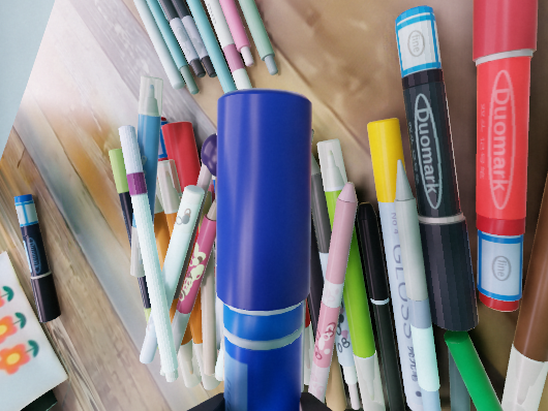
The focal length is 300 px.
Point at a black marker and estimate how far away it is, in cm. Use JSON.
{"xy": [27, 220], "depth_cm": 33.0}
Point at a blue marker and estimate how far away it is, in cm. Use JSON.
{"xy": [252, 338], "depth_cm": 5.6}
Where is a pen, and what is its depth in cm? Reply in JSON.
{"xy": [203, 246], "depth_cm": 17.5}
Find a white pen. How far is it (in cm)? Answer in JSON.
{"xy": [170, 70], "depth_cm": 20.1}
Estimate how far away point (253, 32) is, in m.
0.166
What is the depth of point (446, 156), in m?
0.123
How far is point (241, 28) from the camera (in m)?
0.172
